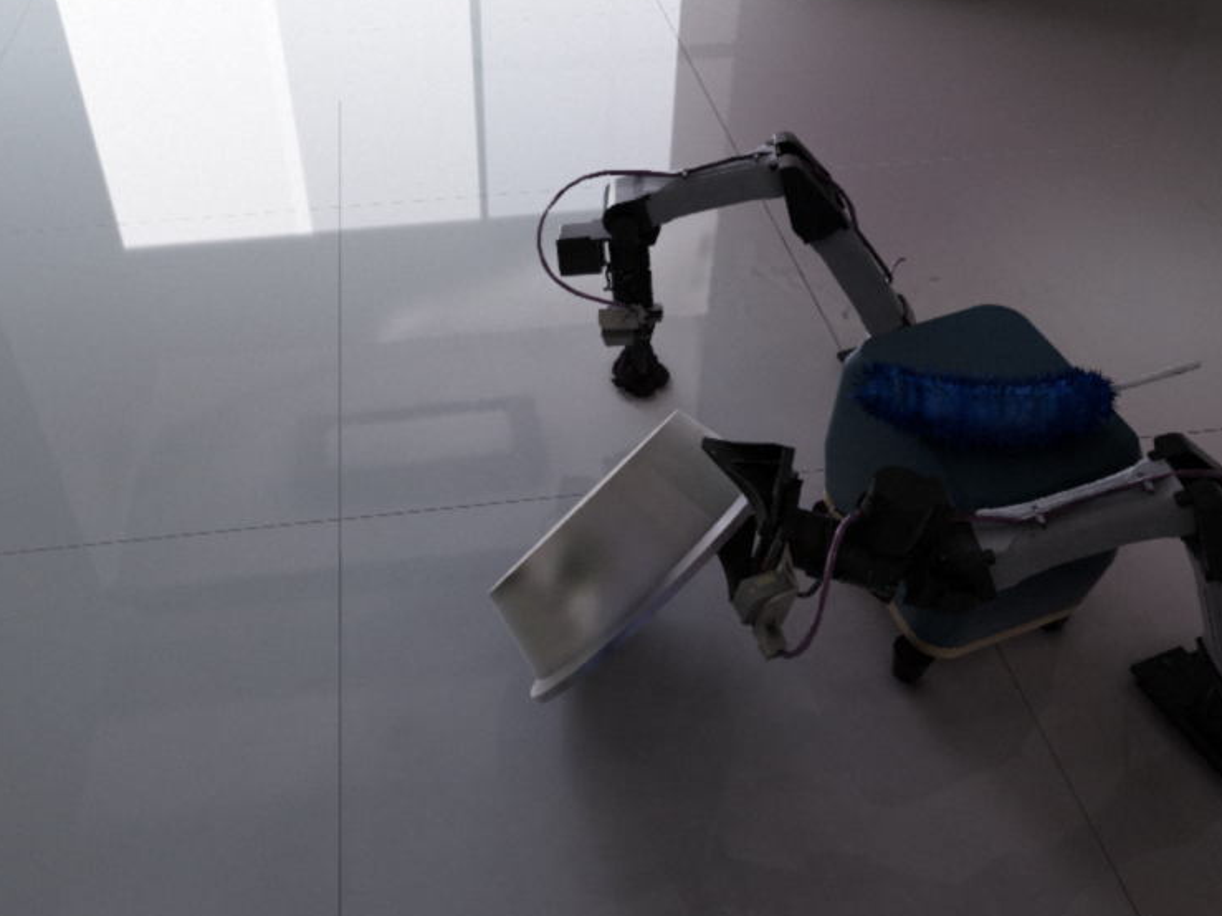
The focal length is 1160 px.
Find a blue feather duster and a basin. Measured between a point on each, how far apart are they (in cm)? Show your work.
Blue feather duster: at (1088, 400), depth ≈ 124.2 cm
Basin: at (602, 551), depth ≈ 115.3 cm
Offset across the image ≈ 54.5 cm
Depth offset = 124.2 - 115.3 = 8.9 cm
Straight-line distance = √(offset across the image² + depth offset²) = √(54.5² + 8.9²) = 55.2 cm
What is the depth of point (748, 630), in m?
1.447
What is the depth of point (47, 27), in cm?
288.9
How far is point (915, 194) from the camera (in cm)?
221.9
